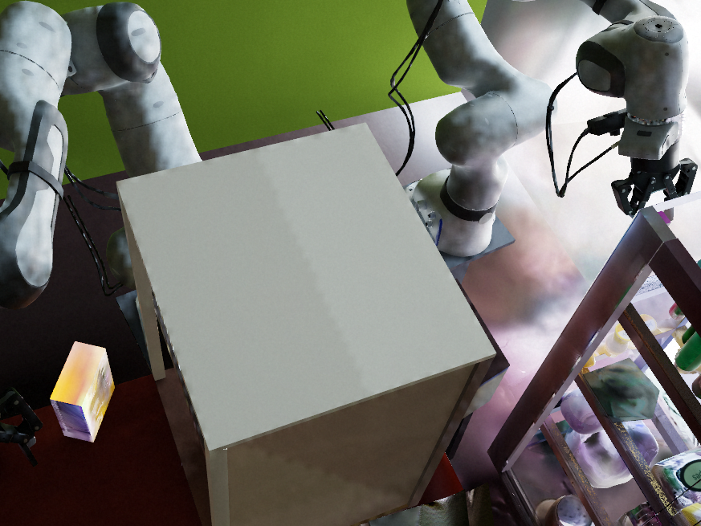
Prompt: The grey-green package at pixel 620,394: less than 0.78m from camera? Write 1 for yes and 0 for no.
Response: 0

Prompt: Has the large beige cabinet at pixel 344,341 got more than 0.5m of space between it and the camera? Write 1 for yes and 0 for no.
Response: 1

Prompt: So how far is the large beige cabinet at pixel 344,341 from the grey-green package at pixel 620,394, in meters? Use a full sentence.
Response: A string stretched from the large beige cabinet at pixel 344,341 to the grey-green package at pixel 620,394 would measure 0.939m.

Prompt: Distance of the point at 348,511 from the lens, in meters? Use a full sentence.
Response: In this image, the depth of the point at 348,511 is roughly 1.048m.

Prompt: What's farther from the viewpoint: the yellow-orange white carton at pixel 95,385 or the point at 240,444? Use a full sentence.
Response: From the camera's viewpoint, the farther of the yellow-orange white carton at pixel 95,385 and the point at 240,444 is the yellow-orange white carton at pixel 95,385.

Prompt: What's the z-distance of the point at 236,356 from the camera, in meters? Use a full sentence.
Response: The point at 236,356 has a depth from the camera of 0.760m.

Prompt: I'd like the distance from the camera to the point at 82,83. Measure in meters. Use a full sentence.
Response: By my estimate, the point at 82,83 is 1.145m from the camera.

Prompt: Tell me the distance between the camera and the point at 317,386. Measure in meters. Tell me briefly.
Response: From the lens, the point at 317,386 is about 0.752m away.

